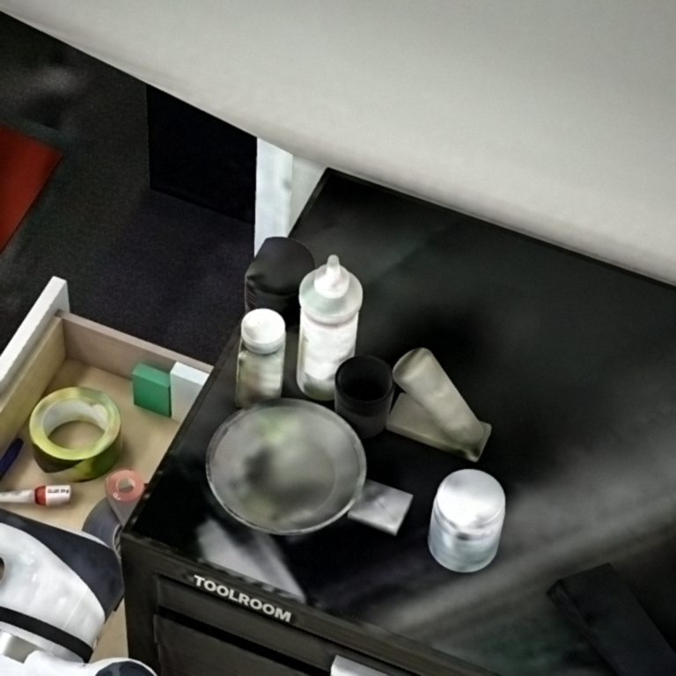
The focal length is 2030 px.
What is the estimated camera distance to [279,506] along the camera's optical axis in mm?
1775

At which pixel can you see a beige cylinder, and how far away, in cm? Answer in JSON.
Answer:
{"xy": [412, 415], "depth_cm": 183.7}

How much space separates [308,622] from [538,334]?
37.0 cm

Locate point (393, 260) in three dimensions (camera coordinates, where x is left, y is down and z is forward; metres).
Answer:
(-0.054, -0.075, 1.964)

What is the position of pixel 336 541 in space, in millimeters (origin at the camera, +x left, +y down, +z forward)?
(1, 178, 1771)

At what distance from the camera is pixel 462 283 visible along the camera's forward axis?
6.398ft

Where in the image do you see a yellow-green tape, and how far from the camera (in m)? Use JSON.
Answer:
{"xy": [62, 470], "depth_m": 2.441}

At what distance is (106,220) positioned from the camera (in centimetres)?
365.1

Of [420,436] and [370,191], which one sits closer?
[420,436]

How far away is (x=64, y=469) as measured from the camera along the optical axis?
2438mm

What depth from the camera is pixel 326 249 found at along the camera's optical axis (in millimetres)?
1967

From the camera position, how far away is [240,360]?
179.5 centimetres

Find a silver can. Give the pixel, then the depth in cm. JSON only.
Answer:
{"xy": [458, 497], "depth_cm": 171.3}

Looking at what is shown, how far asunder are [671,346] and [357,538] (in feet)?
1.216

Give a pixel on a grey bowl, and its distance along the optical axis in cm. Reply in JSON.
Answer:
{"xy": [293, 466], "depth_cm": 180.2}

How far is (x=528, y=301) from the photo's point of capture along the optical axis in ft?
6.370

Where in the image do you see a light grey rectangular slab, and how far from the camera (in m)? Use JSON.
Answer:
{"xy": [379, 502], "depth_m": 1.785}

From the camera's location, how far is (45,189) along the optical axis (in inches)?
145.18

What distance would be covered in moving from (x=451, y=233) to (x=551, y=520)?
1.101 ft

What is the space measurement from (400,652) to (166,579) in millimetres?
221

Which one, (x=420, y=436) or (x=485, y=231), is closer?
(x=420, y=436)

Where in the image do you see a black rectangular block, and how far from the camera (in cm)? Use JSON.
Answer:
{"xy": [623, 629], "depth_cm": 170.8}

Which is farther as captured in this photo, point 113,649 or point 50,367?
point 50,367
